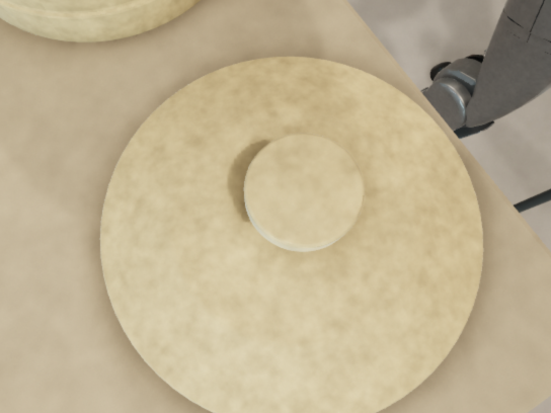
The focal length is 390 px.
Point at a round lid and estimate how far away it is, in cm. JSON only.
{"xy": [274, 257], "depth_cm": 12.3}
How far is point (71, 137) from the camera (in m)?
0.156
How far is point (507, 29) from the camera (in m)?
0.432
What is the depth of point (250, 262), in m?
0.124
